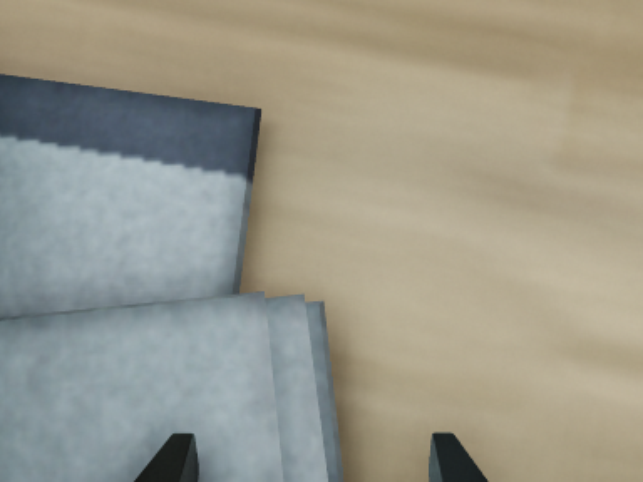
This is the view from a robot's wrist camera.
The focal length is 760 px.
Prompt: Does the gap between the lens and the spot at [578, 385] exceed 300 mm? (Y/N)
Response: N.

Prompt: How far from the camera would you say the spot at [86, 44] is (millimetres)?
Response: 181 mm.

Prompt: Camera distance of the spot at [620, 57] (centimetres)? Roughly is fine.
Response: 18 cm.

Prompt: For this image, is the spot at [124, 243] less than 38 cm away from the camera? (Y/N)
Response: Y.

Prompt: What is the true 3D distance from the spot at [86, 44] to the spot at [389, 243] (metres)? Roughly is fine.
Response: 0.09 m.

